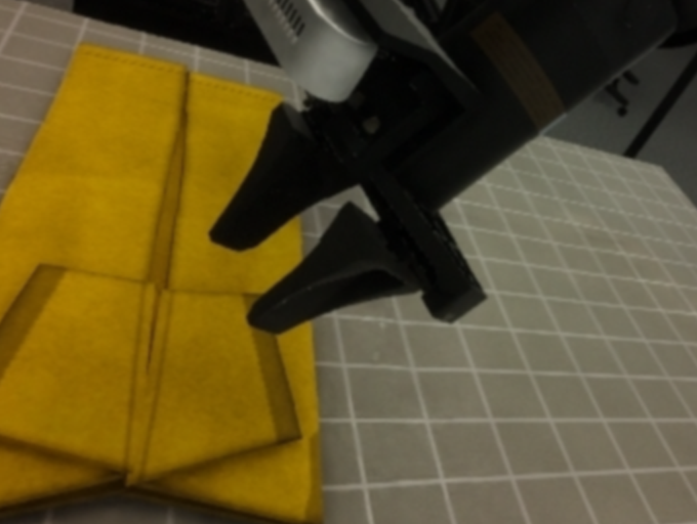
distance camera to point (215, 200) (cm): 43.8
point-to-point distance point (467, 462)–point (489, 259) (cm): 20.3
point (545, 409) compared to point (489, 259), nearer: point (545, 409)
